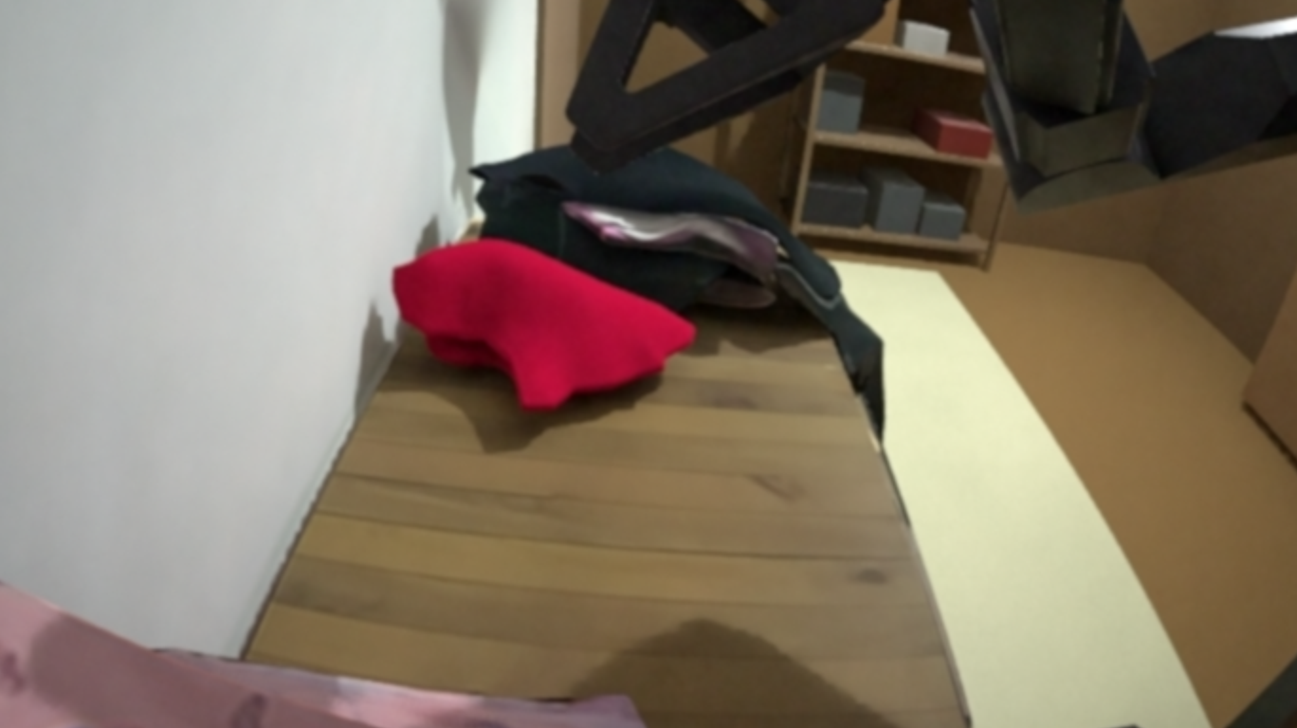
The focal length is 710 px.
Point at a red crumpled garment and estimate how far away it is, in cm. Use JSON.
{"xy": [505, 291], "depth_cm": 66.5}
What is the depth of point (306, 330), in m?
0.547
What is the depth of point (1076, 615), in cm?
134.6
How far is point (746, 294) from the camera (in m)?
0.804
